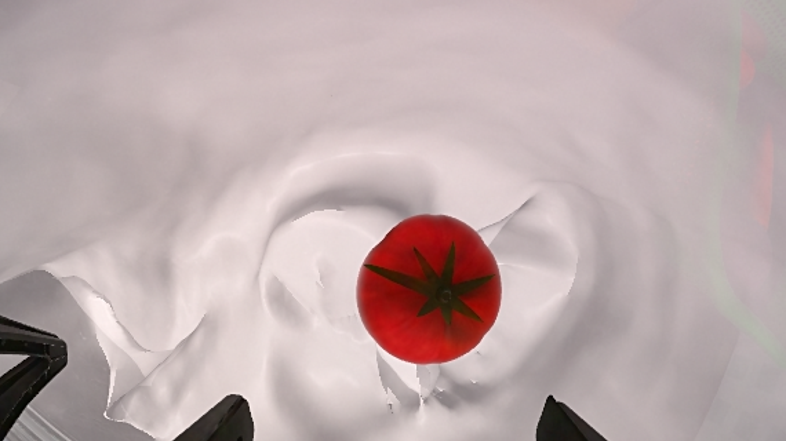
What's the actual width across the red tomato at pixel column 415, row 308? 0.074 meters
